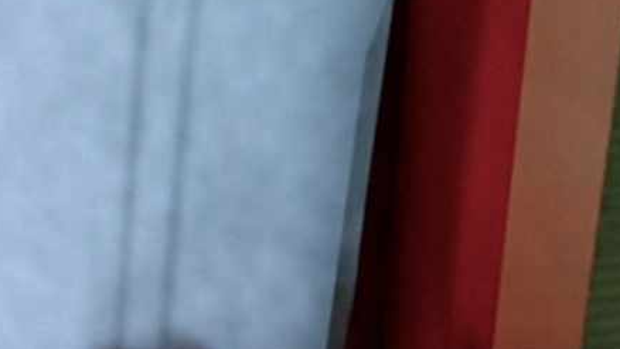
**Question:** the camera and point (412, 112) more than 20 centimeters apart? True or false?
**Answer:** false

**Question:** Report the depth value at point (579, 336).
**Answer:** 9.5 centimeters

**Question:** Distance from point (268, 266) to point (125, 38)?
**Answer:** 2.2 centimeters

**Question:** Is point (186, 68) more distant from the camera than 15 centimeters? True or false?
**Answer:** false

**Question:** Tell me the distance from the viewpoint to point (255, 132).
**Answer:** 8.7 centimeters

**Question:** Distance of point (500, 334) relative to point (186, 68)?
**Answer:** 3.5 centimeters

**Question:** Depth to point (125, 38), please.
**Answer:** 8.7 centimeters

